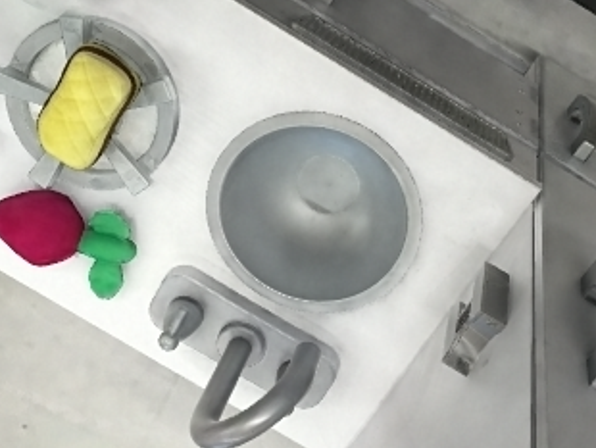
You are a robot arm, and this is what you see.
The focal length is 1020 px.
Is the sink basin near column 310, row 225 further back in the scene than the yellow plushy near column 93, row 72? Answer yes or no.
Yes.

Is the pink plushy near column 33, row 239 further back in the scene than pixel column 427, row 6? Answer yes or no.
No.

Estimate depth: pixel column 227, row 293.
0.798 m.

How much distance separates the camera from pixel column 323, row 24?
0.769 m.

What's the depth of pixel column 335, row 149 in this frame?
0.799 m.

Tell me the distance from the viewpoint to pixel column 450, row 224.
0.743 m.

Give me the range from the camera to pixel column 387, row 320.
0.787 m.

